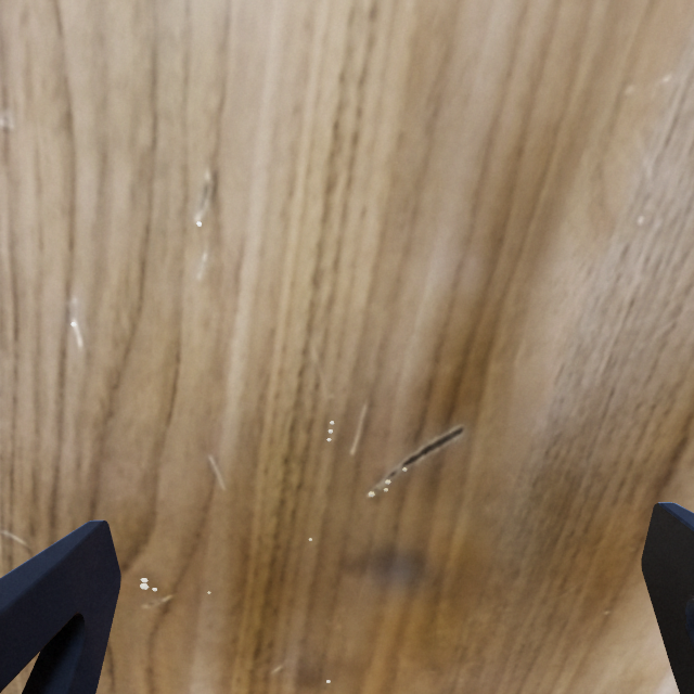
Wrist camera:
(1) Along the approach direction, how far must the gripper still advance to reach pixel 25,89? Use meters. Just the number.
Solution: 0.083
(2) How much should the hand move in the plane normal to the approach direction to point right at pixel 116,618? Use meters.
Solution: left by 0.089, down by 0.117
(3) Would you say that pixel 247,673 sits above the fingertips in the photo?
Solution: No.
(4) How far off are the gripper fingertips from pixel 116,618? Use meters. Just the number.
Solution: 0.169
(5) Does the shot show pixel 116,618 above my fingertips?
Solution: No.
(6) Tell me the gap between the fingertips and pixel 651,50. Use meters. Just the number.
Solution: 0.126
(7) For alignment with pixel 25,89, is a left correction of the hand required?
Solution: Yes.
